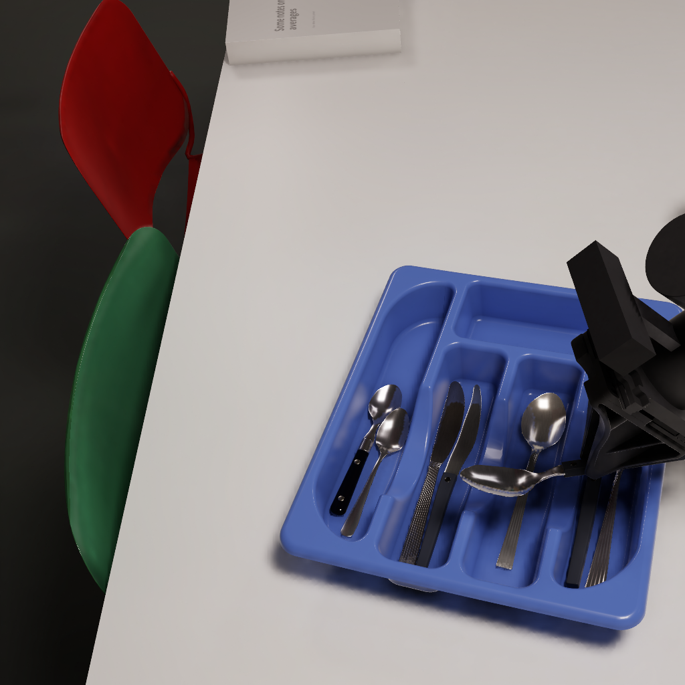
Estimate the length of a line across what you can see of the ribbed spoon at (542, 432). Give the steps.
Physical span ≈ 3.6 cm
Endpoints: (521, 432), (563, 432)
Apparent span = 563 - 521 = 42 px
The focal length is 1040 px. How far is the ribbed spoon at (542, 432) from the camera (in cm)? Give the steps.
Depth = focal length × physical span / apparent span = 1040 × 3.6 / 42 = 89.1 cm
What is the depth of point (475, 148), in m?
1.25
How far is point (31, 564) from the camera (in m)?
1.78
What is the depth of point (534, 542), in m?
0.85
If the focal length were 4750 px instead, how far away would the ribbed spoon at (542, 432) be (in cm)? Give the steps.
Depth = focal length × physical span / apparent span = 4750 × 3.6 / 42 = 407.1 cm
